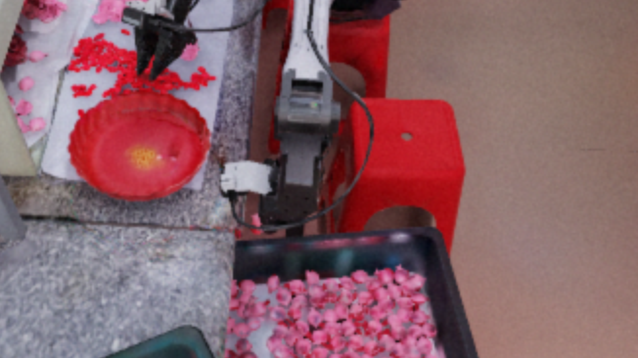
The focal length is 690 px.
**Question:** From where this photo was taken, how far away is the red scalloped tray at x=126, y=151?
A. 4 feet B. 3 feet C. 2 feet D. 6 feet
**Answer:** A. 4 feet

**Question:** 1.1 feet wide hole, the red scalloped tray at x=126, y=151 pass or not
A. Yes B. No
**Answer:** A. Yes

